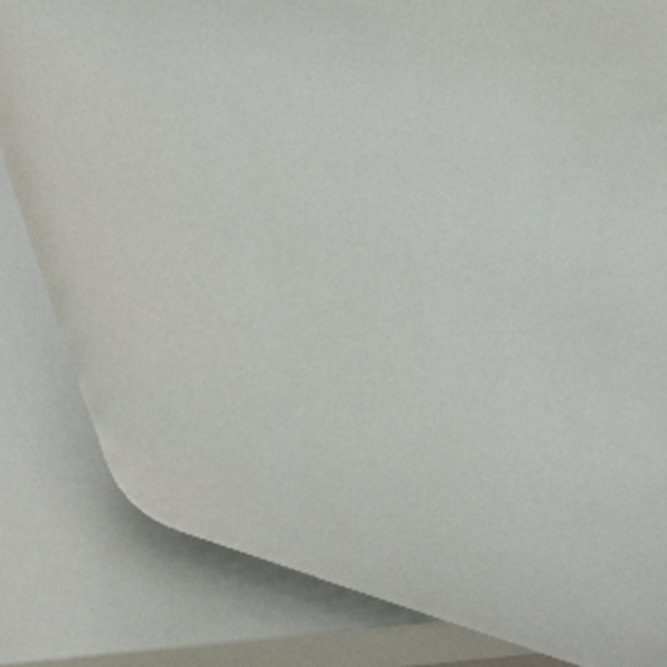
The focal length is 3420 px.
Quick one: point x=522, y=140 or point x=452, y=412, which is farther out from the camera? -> point x=452, y=412
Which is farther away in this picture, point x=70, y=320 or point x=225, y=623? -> point x=225, y=623
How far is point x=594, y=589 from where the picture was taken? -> 0.427m
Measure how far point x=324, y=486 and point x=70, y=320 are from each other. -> 0.040m
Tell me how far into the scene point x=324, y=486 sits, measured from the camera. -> 0.429m
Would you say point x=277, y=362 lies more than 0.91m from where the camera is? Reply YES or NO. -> NO
